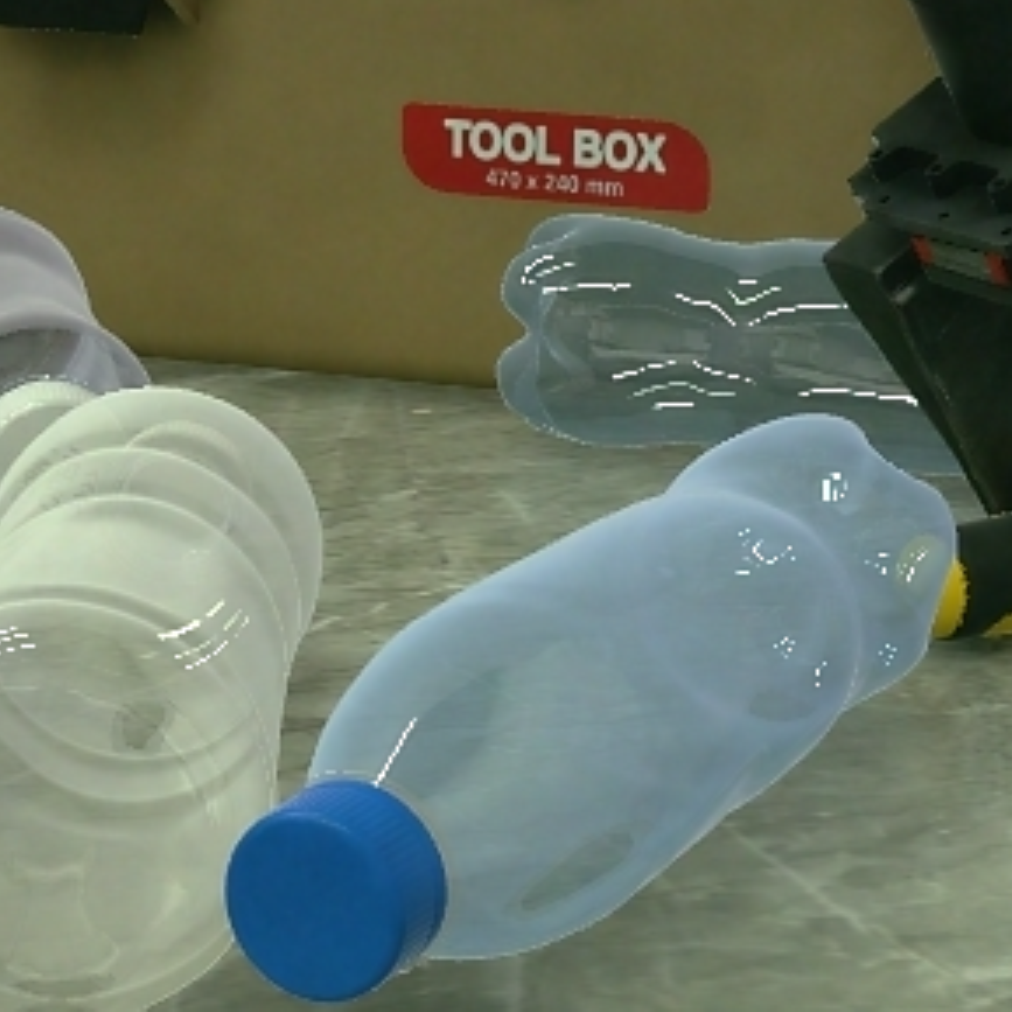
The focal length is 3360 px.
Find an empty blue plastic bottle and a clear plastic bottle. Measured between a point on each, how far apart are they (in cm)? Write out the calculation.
Empty blue plastic bottle: pixel (551, 730), depth ~ 51.6 cm
Clear plastic bottle: pixel (187, 590), depth ~ 53.5 cm
Gap in the image plane ~ 6.1 cm
Depth gap = 53.5 - 51.6 = 1.9 cm
Total distance = sqrt(gap in the image plane**2 + depth gap**2) = sqrt(6.1**2 + 1.9**2) = 6.4 cm
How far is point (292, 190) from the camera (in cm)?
91.1
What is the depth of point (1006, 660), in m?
0.703
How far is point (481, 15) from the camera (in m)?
0.881
